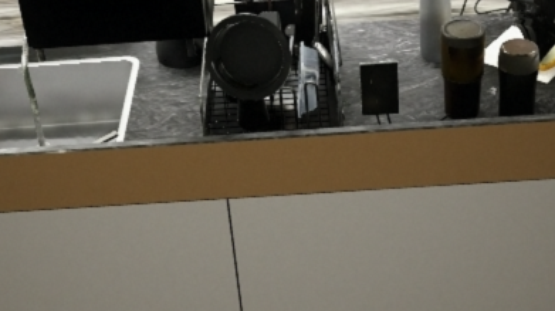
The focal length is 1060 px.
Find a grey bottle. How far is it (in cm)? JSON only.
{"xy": [436, 3], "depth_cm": 235.5}
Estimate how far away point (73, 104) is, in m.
2.625
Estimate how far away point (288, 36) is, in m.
2.454
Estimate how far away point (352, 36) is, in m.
2.576
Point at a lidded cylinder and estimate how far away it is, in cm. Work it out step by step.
Position in the image: (514, 71)
Opposite edges: (498, 77), (537, 77)
Size in pixels = 537 − 498 = 39 px
Real size ≈ 7.7 cm
Distance = focal length × real size / size in pixels = 1060 × 7.7 / 39 = 209.3 cm
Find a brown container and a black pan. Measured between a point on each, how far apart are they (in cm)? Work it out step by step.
Brown container: pixel (470, 63), depth ≈ 214.5 cm
Black pan: pixel (249, 53), depth ≈ 216.7 cm
Gap across the image ≈ 44.8 cm
Depth gap = 216.7 − 214.5 = 2.2 cm
Distance = √(gap across the image² + depth gap²) = √(44.8² + 2.2²) = 44.9 cm
